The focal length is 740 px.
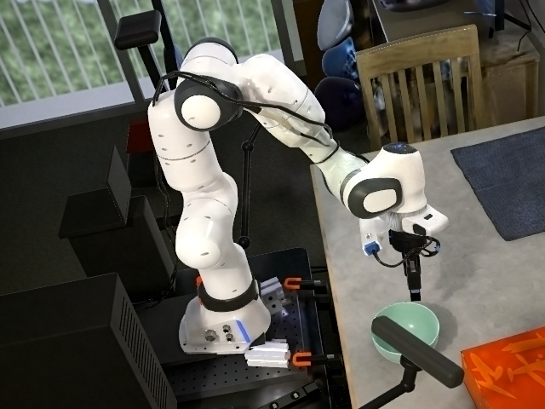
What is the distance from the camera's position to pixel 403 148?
1.485 meters

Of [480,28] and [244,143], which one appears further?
[480,28]

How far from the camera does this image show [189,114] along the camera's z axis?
129.1cm

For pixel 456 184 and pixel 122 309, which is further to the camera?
pixel 456 184

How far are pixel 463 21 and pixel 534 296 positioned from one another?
148.9cm

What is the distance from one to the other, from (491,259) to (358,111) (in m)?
1.354

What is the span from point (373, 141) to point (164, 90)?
1.043 metres

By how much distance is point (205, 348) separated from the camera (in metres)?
1.732

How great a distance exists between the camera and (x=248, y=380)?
5.541 ft

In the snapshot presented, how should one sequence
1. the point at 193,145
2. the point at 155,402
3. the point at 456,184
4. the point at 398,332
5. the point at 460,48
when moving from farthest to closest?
the point at 460,48
the point at 456,184
the point at 155,402
the point at 193,145
the point at 398,332

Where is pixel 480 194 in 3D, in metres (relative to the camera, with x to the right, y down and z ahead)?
(0.567, -0.027, 2.016)

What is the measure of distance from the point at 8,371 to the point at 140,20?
6.267ft

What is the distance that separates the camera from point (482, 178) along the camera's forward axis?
6.778ft

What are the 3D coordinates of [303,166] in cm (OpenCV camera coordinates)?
(15.1, -18.4, 359.0)

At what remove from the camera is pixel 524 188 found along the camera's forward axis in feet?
6.547

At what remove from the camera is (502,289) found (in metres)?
1.744

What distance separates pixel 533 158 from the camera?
2.088 meters
